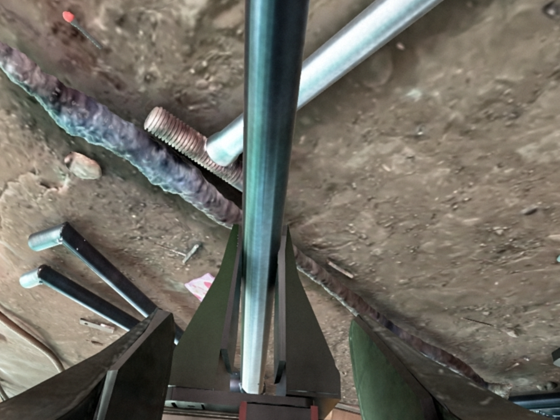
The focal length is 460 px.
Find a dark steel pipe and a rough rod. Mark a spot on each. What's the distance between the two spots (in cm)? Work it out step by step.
Dark steel pipe: pixel (268, 5), depth ≈ 12.4 cm
Rough rod: pixel (60, 106), depth ≈ 30.4 cm
Offset across the image ≈ 12.7 cm
Depth offset = 30.4 − 12.4 = 18.0 cm
Straight-line distance = √(offset across the image² + depth offset²) = √(12.7² + 18.0²) = 22.0 cm
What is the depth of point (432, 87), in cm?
28.3
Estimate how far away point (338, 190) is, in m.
0.369
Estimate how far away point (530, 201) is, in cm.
33.7
